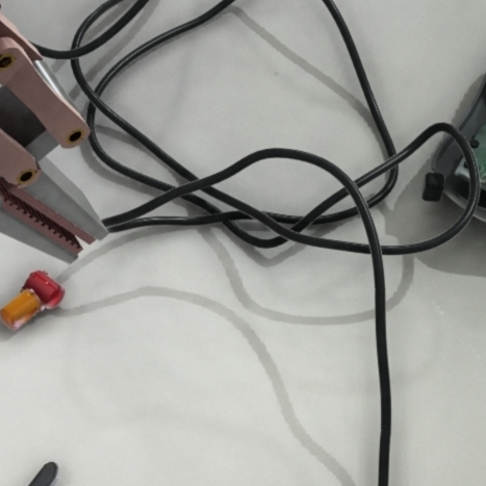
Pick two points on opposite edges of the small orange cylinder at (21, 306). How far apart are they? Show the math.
Real size: about 1.7 cm
Edges: (3, 321), (37, 295)
Size in the image = sqrt((37 - 3)^2 + (321 - 295)^2) = 43 px
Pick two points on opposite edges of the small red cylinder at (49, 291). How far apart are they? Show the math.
Real size: about 1.6 cm
Edges: (29, 275), (61, 301)
Size in the image = sqrt((61 - 29)^2 + (301 - 275)^2) = 41 px
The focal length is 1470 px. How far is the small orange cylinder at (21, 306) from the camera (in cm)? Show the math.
Distance = focal length * real size / size in the image = 1470 * 1.7 / 43 = 58.1 cm
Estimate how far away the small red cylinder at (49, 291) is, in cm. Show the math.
Distance = focal length * real size / size in the image = 1470 * 1.6 / 41 = 57.4 cm
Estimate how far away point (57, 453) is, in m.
0.55
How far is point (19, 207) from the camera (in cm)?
44.5
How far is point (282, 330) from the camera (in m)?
0.58
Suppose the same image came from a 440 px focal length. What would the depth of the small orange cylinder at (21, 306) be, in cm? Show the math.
Distance = focal length * real size / size in the image = 440 * 1.7 / 43 = 17.4 cm
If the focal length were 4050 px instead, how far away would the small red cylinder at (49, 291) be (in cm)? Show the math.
Distance = focal length * real size / size in the image = 4050 * 1.6 / 41 = 158.0 cm
